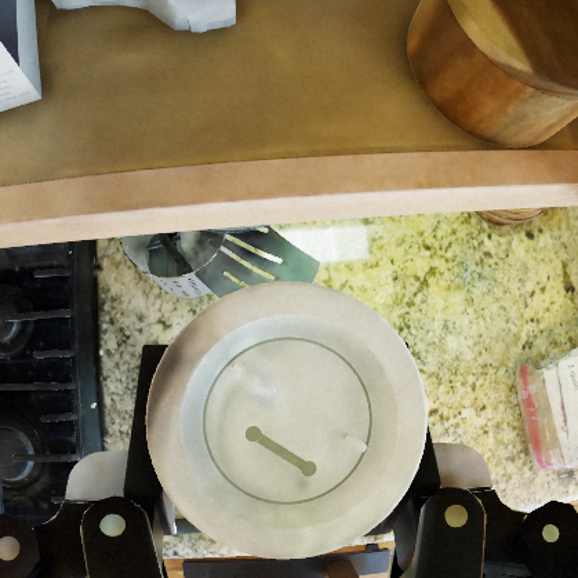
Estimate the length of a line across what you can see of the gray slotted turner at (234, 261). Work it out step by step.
True span ~ 13.4 cm
Opposite edges: (190, 264), (314, 258)
Apparent span = sqrt((314 - 190)**2 + (264 - 258)**2) = 124 px
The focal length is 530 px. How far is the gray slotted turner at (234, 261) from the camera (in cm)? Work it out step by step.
Depth = focal length * true span / apparent span = 530 * 13.4 / 124 = 57.3 cm
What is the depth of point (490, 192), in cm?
23.3
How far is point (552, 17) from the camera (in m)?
0.17
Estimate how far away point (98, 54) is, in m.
0.24
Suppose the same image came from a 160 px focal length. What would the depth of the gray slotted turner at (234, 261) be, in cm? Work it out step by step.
Depth = focal length * true span / apparent span = 160 * 13.4 / 124 = 17.3 cm
